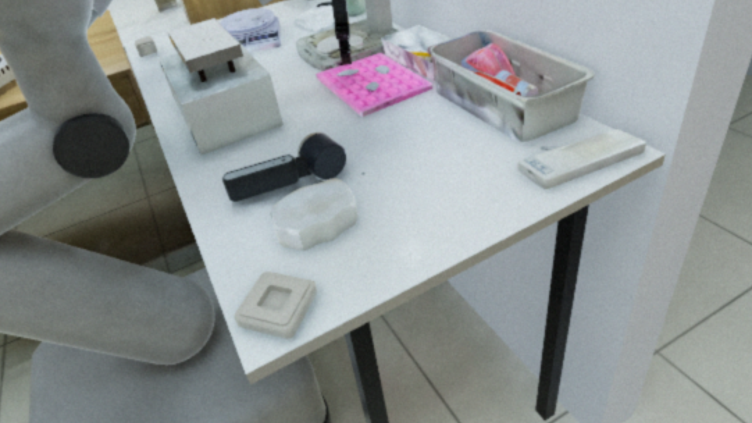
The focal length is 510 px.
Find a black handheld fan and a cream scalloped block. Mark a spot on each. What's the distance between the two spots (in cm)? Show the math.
Black handheld fan: at (310, 152), depth ≈ 70.9 cm
Cream scalloped block: at (331, 213), depth ≈ 61.9 cm
Difference across the image ≈ 8.4 cm
Depth difference = 70.9 - 61.9 = 9.0 cm
Straight-line distance = sqrt(difference across the image^2 + depth difference^2) = sqrt(8.4^2 + 9.0^2) = 12.3 cm
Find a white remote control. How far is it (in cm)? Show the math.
Position in the image: (563, 170)
Edges: (525, 177), (641, 140)
Span in the image = sqrt((641 - 525)^2 + (177 - 140)^2) = 122 px
Actual span ≈ 16.8 cm
Distance from the camera = focal length * actual span / span in the image = 510 * 16.8 / 122 = 70.2 cm
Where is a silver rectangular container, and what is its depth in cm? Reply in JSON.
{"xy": [510, 113], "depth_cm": 72.9}
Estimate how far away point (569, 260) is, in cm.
86.0
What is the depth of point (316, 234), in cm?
61.8
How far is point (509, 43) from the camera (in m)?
0.86
